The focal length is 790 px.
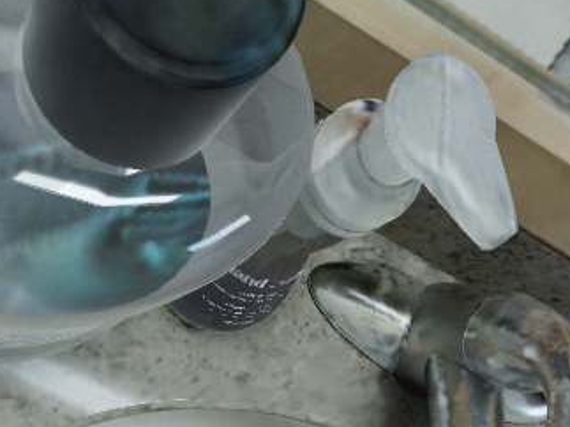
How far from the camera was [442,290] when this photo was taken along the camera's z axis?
1.358 ft

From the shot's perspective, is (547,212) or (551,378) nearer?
(551,378)

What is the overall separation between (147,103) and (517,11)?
0.195m

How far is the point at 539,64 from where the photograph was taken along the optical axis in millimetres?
304

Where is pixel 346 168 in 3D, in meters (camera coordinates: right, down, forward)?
(0.019, -0.014, 0.257)

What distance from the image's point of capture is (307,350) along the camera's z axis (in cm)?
40.7

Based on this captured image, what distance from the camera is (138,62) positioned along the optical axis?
0.117m

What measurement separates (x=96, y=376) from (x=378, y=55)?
0.621 ft

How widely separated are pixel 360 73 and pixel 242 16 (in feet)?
0.654

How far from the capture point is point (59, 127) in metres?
0.148

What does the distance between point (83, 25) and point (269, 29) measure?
29mm

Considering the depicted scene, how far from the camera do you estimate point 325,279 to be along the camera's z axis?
1.338 feet

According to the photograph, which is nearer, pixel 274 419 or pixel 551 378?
pixel 551 378

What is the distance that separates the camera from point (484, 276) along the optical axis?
1.432 ft

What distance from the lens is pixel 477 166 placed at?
9.04 inches

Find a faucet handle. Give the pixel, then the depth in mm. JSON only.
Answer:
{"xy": [526, 350], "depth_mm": 342}

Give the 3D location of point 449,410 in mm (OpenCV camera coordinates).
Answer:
(75, 90, 363)
